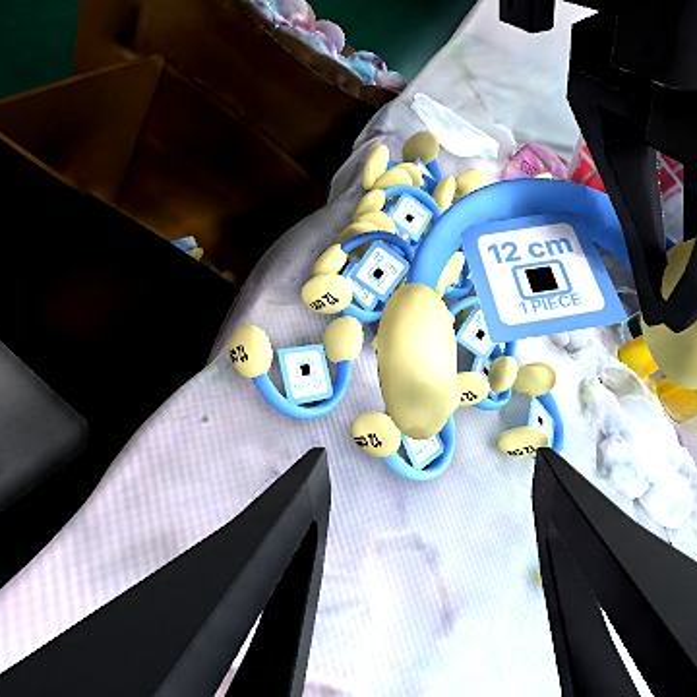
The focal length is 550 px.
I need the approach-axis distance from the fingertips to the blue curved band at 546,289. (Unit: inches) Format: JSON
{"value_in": 2.7}
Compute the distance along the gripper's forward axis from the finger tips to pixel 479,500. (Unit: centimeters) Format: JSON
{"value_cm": 28.2}
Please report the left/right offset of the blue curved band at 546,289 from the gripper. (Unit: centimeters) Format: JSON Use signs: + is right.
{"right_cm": 3.6}
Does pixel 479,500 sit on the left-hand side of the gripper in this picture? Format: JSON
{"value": false}
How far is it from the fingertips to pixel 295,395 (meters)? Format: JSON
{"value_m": 0.341}
